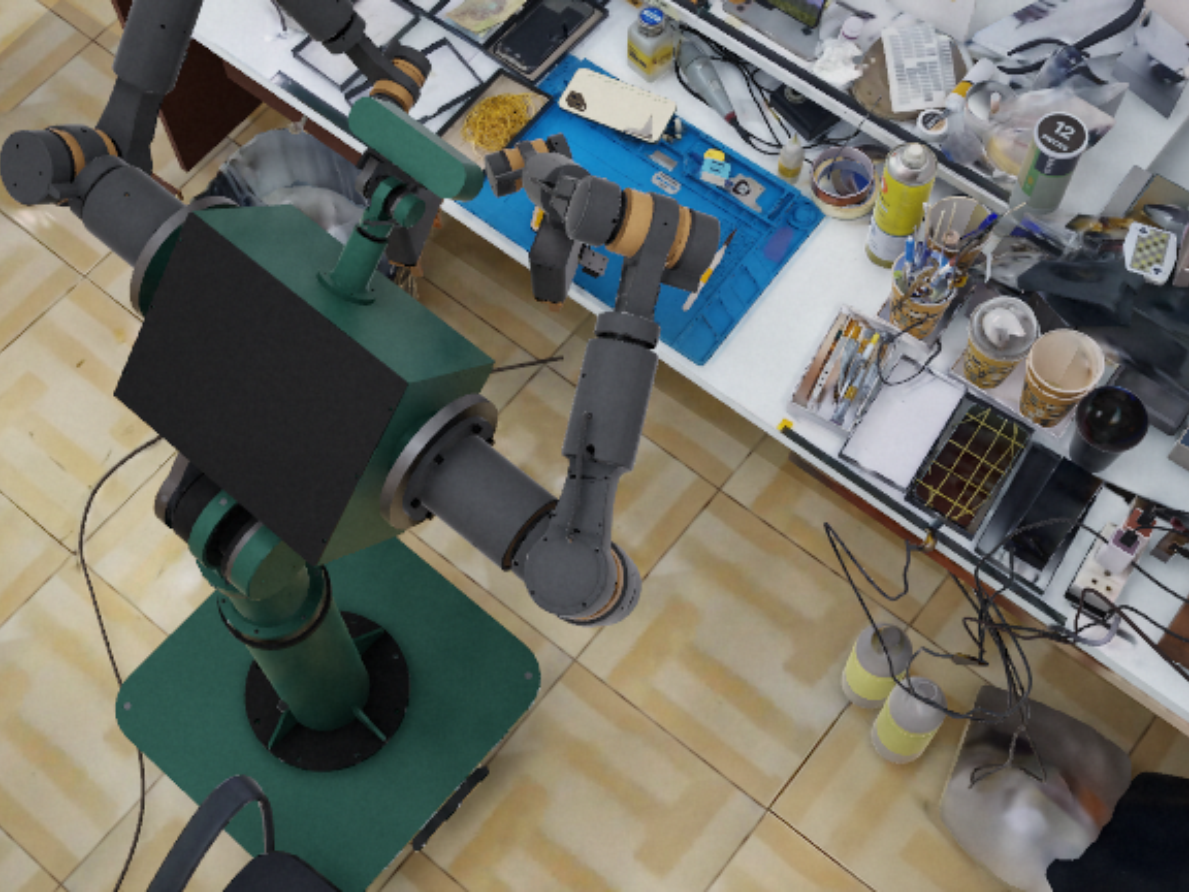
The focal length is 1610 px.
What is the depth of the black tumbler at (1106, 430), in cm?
191.3
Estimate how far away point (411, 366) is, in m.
1.634
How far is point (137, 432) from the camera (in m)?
2.931
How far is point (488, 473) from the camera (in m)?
1.643
